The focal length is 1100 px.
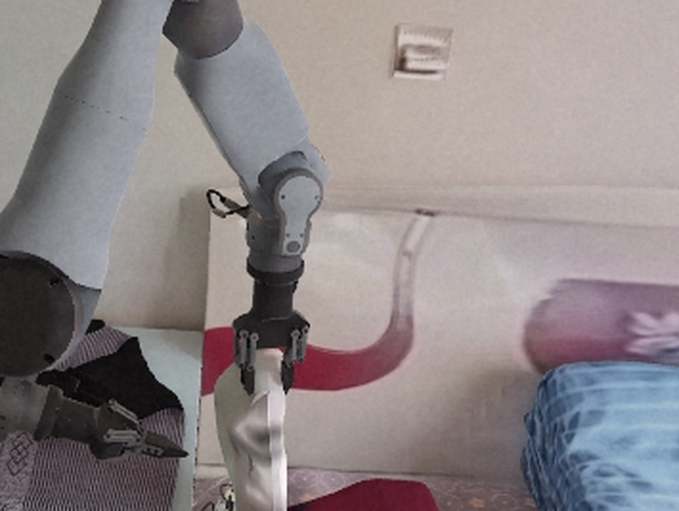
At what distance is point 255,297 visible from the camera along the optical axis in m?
1.306

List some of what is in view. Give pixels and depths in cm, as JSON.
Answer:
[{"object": "folded cream garment", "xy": [234, 410], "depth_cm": 141.4}]

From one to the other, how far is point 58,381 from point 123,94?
2.861ft

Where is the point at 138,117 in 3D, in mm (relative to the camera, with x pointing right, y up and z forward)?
(-172, 118, 943)

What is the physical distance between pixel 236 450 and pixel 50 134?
0.586 m

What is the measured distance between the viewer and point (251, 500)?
1.388 meters

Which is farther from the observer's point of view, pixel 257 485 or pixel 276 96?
pixel 257 485

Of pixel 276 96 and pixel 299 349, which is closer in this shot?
pixel 276 96

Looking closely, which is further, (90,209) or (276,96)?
(276,96)

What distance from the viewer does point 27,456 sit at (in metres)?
1.564

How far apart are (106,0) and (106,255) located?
217mm

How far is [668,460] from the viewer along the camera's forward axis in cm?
172.7

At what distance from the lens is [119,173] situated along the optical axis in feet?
3.093

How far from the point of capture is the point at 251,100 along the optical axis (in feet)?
3.609

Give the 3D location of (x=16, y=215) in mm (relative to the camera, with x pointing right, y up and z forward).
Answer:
(-272, 34, 918)

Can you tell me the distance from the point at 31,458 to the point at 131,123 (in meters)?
0.788

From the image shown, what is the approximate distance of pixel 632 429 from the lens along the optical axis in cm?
176.0

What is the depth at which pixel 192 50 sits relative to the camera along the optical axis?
1.035 metres
